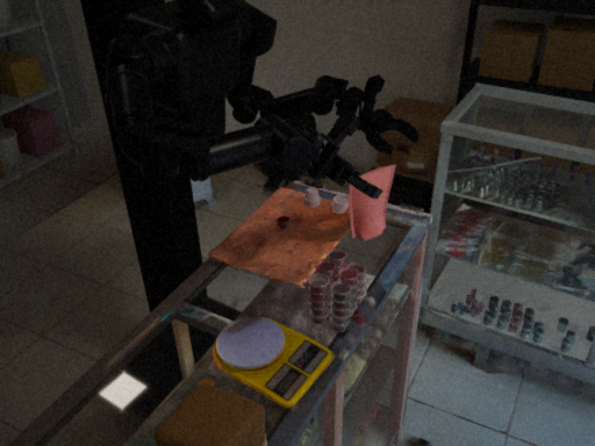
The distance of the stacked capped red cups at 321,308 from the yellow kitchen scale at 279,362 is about 16cm.
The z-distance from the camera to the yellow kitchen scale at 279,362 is 116cm.
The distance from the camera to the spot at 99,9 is 150cm.
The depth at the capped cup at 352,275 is 124cm.
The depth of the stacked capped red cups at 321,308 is 126cm.
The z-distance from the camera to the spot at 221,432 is 91cm.
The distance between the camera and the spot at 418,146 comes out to 321cm.
